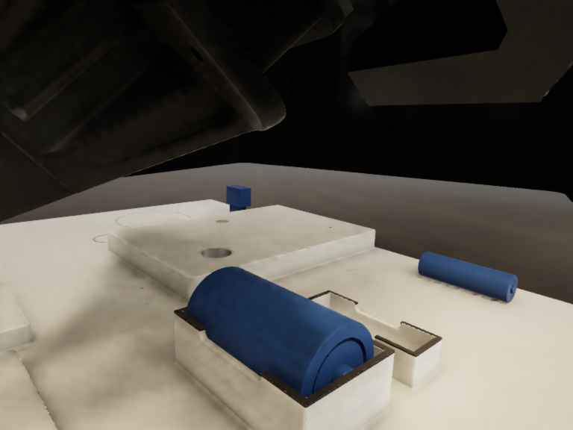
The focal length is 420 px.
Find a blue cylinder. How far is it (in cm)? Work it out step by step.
Location: (499, 290)
Endpoints: (463, 288), (471, 263)
Size in pixels = √((471 − 463)² + (288 − 263)²) = 26 px
Actual size ≈ 1.4 cm
Depth = focal length × actual size ÷ size in pixels = 420 × 1.4 ÷ 26 = 22.6 cm
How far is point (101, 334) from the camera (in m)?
0.169
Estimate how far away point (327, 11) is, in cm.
7.0
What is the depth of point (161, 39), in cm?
7.7
